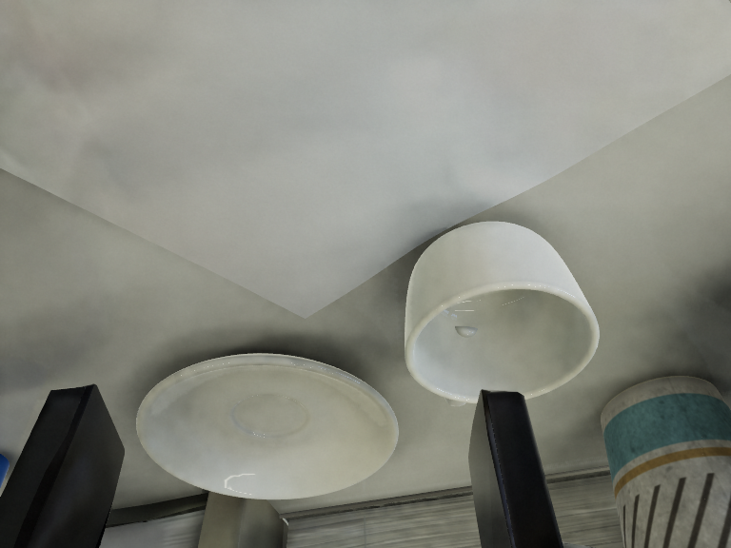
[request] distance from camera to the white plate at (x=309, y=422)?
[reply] 30.9 cm
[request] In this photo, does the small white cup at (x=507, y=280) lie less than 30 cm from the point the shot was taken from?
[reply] yes
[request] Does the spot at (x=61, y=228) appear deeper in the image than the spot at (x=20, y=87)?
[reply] yes
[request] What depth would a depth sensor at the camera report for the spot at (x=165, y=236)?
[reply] 23.4 cm
